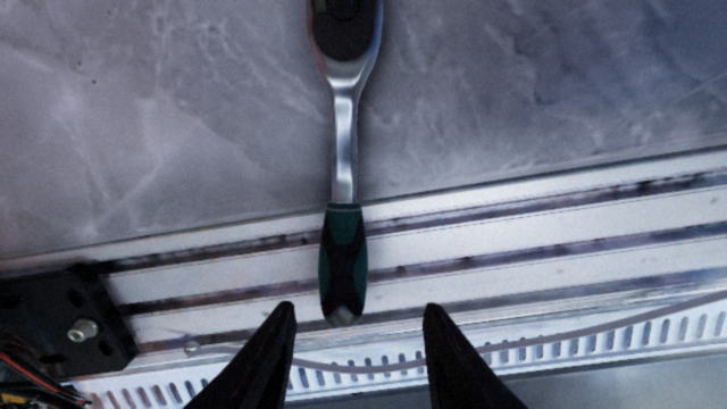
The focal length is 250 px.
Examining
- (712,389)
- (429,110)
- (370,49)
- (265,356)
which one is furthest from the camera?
(712,389)

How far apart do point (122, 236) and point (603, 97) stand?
250mm

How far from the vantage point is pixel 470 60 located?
0.364 ft

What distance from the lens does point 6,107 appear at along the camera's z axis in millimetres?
117

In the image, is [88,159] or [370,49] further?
[88,159]

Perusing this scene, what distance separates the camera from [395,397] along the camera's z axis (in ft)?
0.559

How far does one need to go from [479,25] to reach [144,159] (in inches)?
6.52

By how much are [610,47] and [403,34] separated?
8.9 cm

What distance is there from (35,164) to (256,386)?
6.39 inches

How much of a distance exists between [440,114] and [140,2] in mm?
134

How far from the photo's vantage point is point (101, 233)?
138 mm

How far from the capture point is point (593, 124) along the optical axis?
120mm

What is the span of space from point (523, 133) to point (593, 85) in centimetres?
3.4

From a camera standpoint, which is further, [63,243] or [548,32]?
[63,243]

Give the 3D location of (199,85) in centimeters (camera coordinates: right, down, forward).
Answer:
(-7.4, -5.3, 11.4)

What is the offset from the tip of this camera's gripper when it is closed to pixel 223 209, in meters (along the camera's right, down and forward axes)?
(-0.072, -0.041, 0.034)

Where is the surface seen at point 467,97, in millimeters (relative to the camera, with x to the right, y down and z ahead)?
(47, -49, 116)

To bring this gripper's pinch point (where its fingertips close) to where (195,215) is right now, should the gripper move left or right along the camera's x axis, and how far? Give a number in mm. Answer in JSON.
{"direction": "left", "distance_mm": 87}

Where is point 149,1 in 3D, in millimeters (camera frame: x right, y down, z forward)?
(-88, -83, 104)

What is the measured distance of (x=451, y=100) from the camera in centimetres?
11.6

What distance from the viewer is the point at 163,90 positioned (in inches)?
4.52

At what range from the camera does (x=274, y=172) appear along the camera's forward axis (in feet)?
0.416

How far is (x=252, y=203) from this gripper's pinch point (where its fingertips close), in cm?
7.8

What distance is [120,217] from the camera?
13.5cm

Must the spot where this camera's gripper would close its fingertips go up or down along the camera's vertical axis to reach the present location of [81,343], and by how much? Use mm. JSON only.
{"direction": "down", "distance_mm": 38}

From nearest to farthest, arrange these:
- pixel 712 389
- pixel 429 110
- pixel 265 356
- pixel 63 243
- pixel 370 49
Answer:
pixel 265 356 < pixel 370 49 < pixel 429 110 < pixel 63 243 < pixel 712 389

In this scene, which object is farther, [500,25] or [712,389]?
[712,389]
